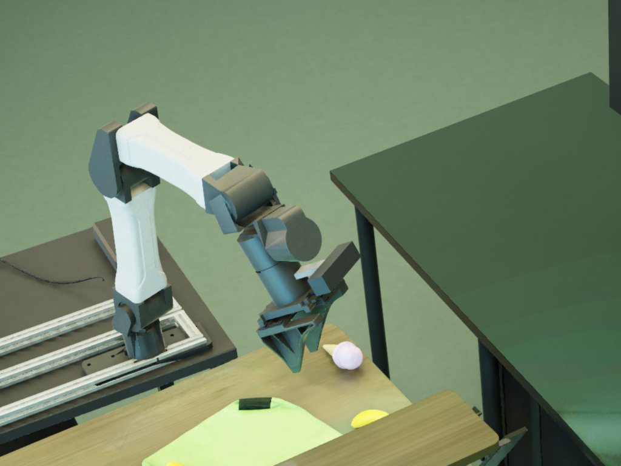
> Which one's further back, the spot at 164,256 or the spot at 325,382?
the spot at 164,256
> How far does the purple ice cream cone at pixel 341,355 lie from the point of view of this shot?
2.41 meters
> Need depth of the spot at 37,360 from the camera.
2.57 meters
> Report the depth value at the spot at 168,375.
2.54 meters
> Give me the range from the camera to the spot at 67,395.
2.50 meters
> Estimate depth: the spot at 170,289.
2.48 meters
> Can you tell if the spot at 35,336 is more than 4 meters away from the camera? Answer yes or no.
no
